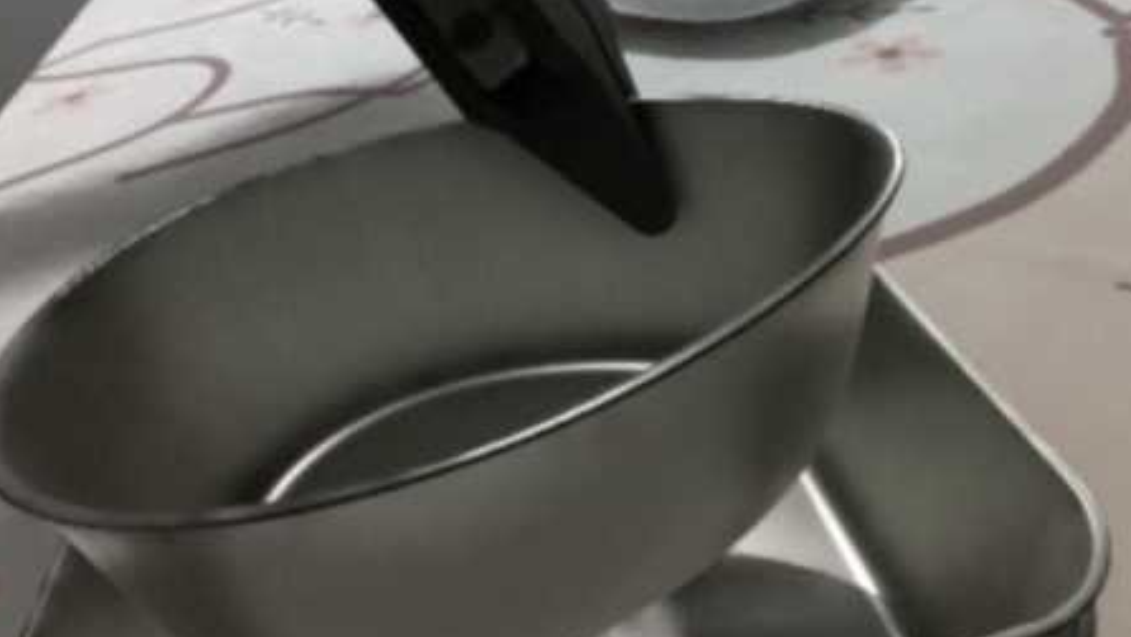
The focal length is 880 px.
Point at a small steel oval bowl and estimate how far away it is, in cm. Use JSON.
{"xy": [445, 392], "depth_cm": 15.8}
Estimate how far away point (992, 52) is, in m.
0.35
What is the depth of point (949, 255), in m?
0.24
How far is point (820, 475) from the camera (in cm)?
16.9
